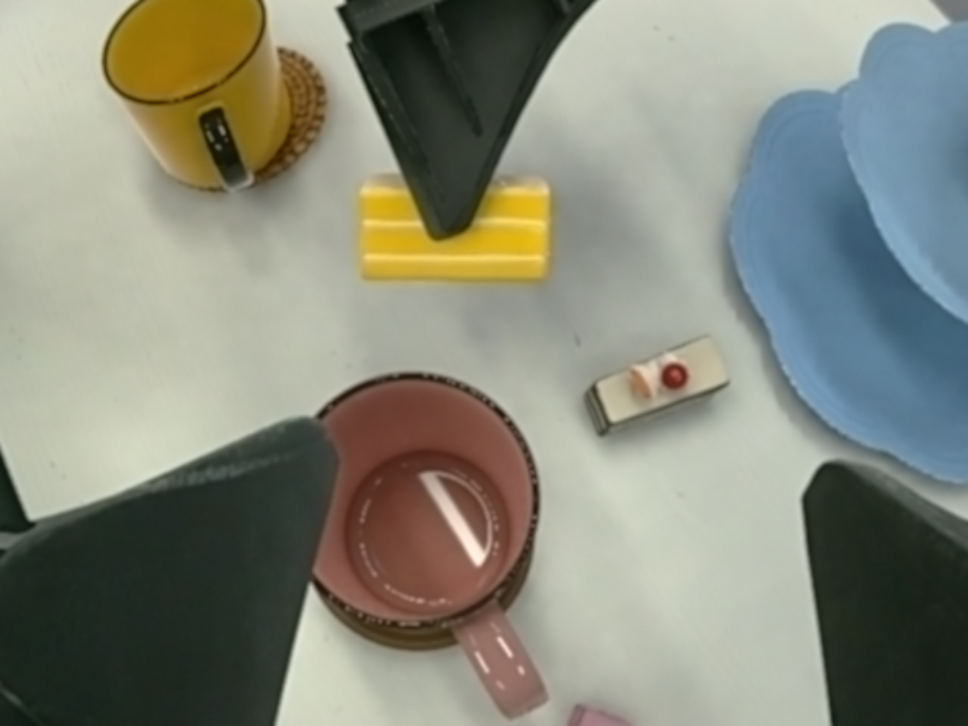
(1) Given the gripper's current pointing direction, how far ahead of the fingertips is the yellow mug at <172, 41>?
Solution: 11.8 in.
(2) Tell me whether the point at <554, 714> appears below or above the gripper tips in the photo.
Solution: Below.
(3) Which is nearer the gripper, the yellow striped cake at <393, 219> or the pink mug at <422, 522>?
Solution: The yellow striped cake.
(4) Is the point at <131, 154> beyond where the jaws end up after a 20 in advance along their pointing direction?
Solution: No.
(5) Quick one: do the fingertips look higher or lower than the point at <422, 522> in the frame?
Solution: Higher.
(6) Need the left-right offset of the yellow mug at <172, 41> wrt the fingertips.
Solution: Left: 9.3 in.
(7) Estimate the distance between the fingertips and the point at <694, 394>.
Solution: 9.6 in.
